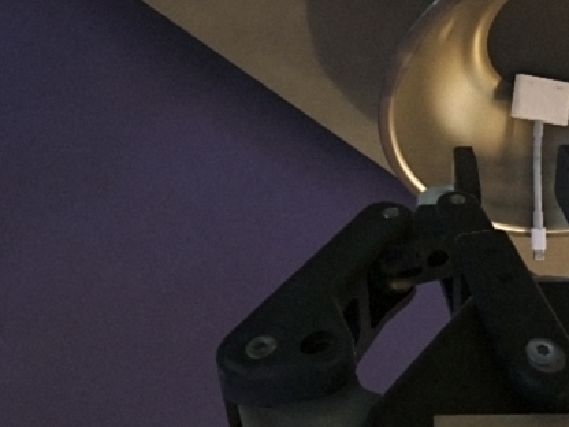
The depth at the white video adapter located at (550, 101) is 24.0 cm.
Looking through the camera, pixel (400, 366) is about 29.8 cm away.
For pixel (322, 270) versus pixel (326, 71), closer to the camera is pixel (322, 270).
Between pixel (211, 426) and pixel (231, 74), the lens is nearest to pixel (211, 426).
